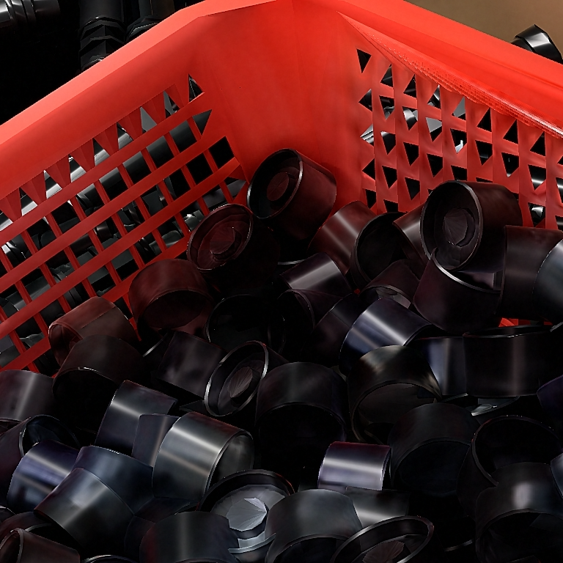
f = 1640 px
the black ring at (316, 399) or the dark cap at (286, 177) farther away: the dark cap
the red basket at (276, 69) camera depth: 51.3 centimetres
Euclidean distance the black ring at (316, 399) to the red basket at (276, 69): 13.0 centimetres
